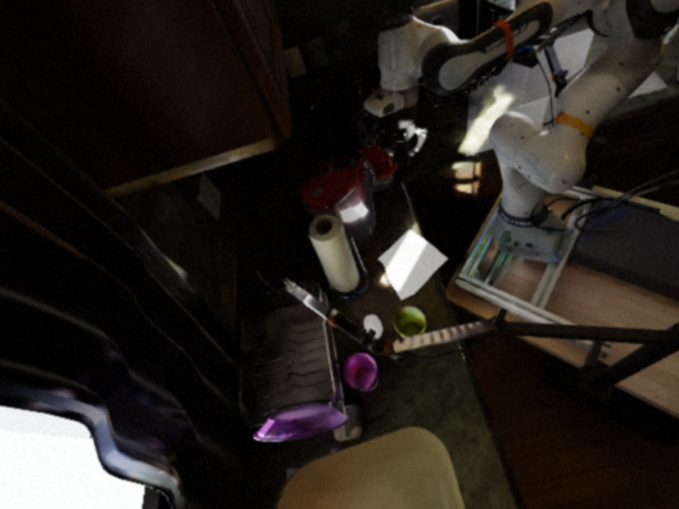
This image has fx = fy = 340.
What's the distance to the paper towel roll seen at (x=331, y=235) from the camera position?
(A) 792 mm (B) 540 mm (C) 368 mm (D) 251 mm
A
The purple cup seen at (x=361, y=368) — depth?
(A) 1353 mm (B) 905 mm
B
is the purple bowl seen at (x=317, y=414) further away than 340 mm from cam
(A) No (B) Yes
B
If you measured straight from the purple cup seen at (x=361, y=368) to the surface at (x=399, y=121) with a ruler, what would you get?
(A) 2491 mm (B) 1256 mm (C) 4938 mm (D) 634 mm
D
